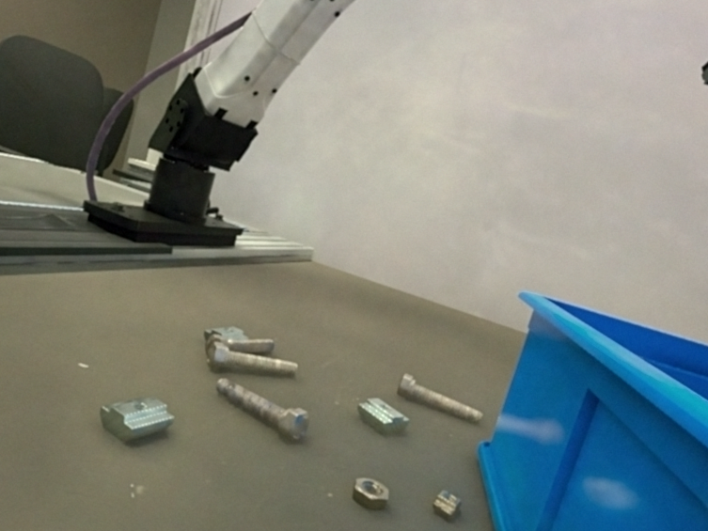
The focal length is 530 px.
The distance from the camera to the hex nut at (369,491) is 20.3 cm.
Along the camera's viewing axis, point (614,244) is 73.4 cm out.
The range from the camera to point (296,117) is 88.0 cm.
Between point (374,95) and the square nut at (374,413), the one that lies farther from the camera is point (374,95).
